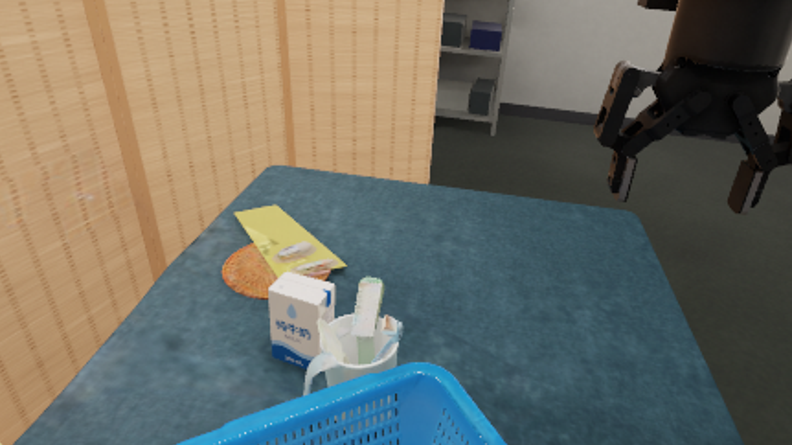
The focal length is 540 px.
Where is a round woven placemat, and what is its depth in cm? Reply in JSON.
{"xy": [245, 276], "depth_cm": 78.5}
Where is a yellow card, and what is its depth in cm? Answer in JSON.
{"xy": [300, 247], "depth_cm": 83.7}
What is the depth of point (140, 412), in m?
0.572
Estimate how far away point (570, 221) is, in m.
1.041
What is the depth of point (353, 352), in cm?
60.2
